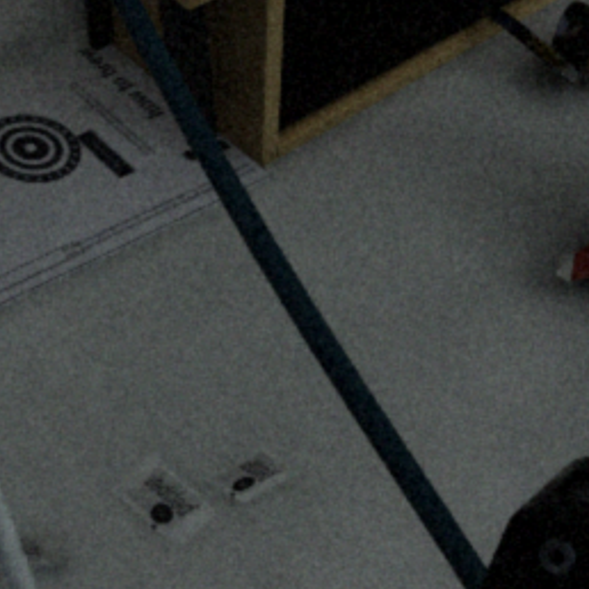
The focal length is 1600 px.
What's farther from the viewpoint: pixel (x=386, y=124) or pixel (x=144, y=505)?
From the camera's viewpoint, the farther of pixel (x=386, y=124) and pixel (x=144, y=505) is pixel (x=386, y=124).
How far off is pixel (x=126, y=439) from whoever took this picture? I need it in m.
Along the camera's viewing axis, pixel (x=126, y=439) is 0.605m out.
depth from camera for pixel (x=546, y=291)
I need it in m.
Seen from the camera, pixel (x=546, y=291) lies at a depth of 0.666m.
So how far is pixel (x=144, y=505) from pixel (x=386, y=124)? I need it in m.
Pixel (x=144, y=505) and pixel (x=386, y=124) sit about 0.236m from each other.
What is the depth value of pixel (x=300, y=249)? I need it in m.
The picture puts pixel (x=300, y=249) at a depth of 0.676m.
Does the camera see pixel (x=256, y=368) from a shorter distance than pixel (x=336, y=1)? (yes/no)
Yes.
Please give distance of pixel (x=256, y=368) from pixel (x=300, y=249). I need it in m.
The real-world distance between pixel (x=256, y=368) and pixel (x=300, y=249) is approximately 0.068m.
